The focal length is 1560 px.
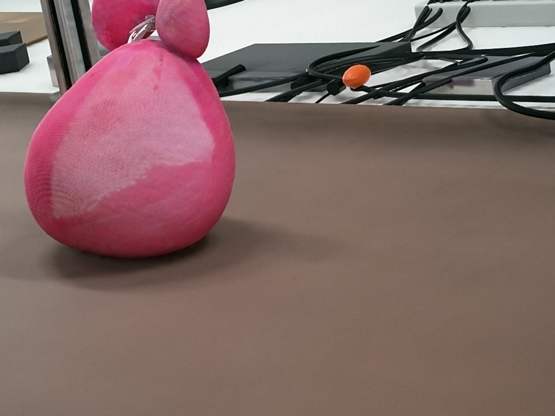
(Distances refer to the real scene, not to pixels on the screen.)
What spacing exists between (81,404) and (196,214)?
0.247 metres

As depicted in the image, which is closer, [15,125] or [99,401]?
[99,401]

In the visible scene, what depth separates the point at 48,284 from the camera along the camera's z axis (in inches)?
46.01

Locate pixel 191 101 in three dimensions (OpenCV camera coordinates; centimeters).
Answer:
(-6.4, -7.9, 116.4)

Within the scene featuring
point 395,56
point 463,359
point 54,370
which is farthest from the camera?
point 395,56

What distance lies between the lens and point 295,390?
0.897m

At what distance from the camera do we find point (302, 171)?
53.09 inches

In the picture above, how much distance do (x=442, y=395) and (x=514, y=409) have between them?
47 millimetres

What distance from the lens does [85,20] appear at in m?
1.779

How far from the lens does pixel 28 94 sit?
1910 mm

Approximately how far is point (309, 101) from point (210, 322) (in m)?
0.659

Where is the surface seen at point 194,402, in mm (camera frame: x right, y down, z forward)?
(-48, 113, 906)

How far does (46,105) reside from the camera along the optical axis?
1.828 meters

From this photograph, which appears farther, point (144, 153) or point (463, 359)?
point (144, 153)

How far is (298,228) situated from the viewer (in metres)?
1.193

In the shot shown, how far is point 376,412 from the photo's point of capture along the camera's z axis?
850 mm

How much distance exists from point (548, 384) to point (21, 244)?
572mm
